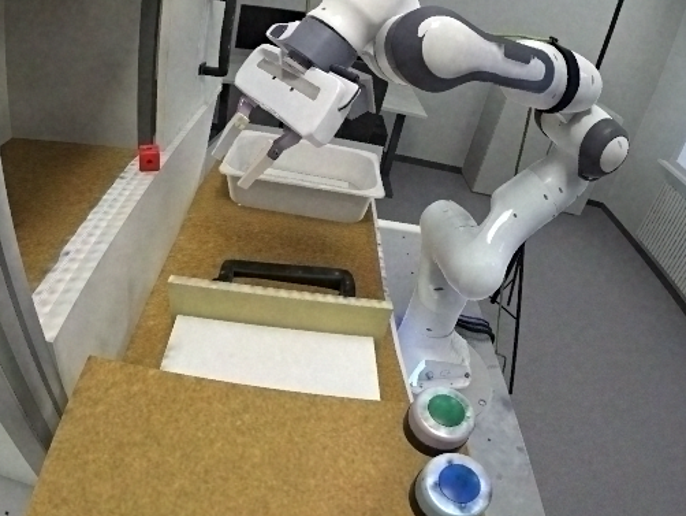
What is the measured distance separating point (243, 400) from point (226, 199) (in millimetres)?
794

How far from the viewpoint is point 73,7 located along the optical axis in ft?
1.98

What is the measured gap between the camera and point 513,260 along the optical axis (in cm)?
210.3

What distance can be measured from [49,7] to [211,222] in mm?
606

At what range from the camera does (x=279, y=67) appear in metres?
0.56

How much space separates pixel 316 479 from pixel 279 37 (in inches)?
20.43

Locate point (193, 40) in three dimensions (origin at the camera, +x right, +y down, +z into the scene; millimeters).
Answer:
(-302, -431, 803)

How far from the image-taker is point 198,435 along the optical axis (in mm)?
387

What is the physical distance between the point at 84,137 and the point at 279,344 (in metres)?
0.54

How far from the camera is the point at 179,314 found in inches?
25.92

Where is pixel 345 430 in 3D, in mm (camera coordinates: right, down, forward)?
(1, 170, 428)

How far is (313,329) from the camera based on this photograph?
0.68m

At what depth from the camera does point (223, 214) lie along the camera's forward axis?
108.4cm

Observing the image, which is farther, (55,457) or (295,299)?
(295,299)

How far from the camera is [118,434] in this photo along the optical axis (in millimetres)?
364

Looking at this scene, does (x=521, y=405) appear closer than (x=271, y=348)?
No

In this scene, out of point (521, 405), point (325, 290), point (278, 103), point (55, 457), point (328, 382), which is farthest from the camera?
point (521, 405)
